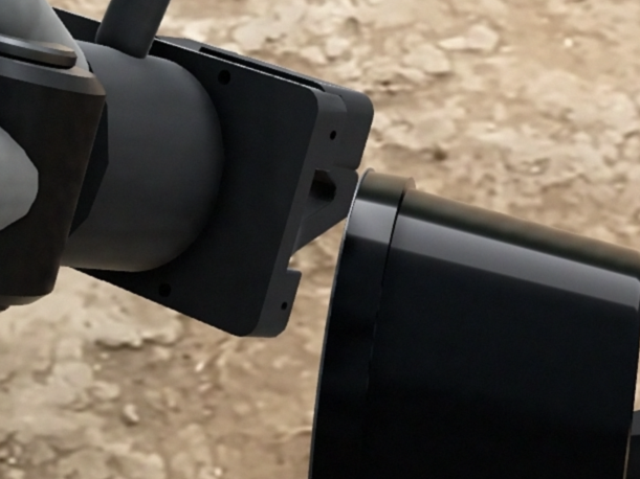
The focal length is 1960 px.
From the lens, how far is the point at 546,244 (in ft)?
2.01

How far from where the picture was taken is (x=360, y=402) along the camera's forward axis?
0.58 metres

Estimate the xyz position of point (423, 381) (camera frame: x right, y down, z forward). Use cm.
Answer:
(3.1, 4.2, 58.0)

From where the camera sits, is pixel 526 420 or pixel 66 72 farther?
pixel 526 420

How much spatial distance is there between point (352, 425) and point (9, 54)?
0.705ft

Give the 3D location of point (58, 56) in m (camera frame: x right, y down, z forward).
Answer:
(-0.054, -0.038, 0.404)

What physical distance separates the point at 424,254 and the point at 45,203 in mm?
216

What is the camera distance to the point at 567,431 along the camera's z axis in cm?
58.1

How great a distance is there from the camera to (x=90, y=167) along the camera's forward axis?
463 mm

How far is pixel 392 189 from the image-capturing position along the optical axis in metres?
0.62

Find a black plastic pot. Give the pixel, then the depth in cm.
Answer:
[489, 390], 58.1 cm

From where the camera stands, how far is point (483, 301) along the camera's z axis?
0.59 m

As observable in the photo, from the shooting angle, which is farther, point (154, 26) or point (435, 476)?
point (435, 476)

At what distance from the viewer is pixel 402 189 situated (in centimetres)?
62.0

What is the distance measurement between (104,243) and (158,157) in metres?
0.03

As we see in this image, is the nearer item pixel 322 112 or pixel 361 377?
pixel 322 112

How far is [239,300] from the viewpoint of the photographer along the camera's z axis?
0.49 meters

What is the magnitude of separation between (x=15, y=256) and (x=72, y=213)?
0.072 ft
